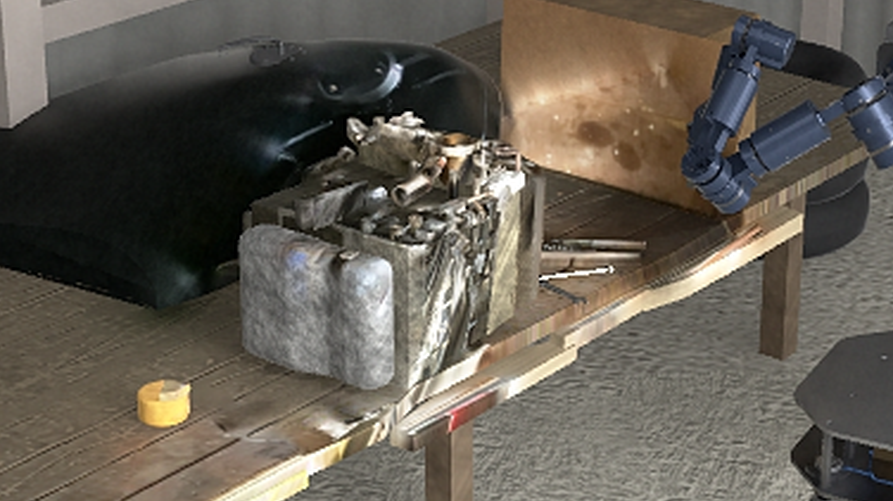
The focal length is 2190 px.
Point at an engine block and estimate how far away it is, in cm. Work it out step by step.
Position in the image: (421, 286)
Edge pixels: (382, 384), (399, 116)
Size in pixels = √((399 - 382)² + (384 - 116)²) = 269 px
Real size ≈ 49.1 cm
Distance = focal length · real size / size in pixels = 2190 · 49.1 / 269 = 399.7 cm
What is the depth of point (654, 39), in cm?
450.5
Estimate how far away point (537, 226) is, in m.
4.04
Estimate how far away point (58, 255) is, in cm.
415.3
